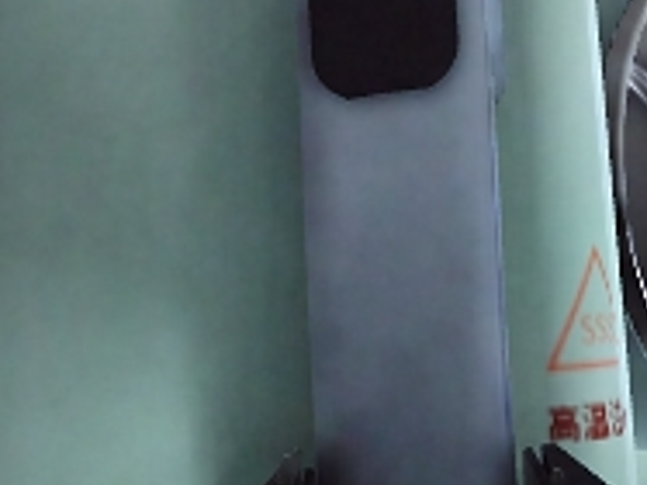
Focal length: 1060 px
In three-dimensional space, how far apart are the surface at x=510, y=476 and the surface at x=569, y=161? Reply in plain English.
5.5 centimetres or so.

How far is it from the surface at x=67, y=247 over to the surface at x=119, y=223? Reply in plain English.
Close to 1.0 centimetres.

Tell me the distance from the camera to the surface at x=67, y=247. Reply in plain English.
Around 17.4 centimetres.

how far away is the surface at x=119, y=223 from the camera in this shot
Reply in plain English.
It's 17.2 centimetres away.

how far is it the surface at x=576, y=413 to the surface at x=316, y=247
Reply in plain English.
The distance is about 5.2 centimetres.

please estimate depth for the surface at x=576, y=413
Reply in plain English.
15.1 centimetres.

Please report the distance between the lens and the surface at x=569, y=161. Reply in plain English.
Estimated at 15.5 centimetres.

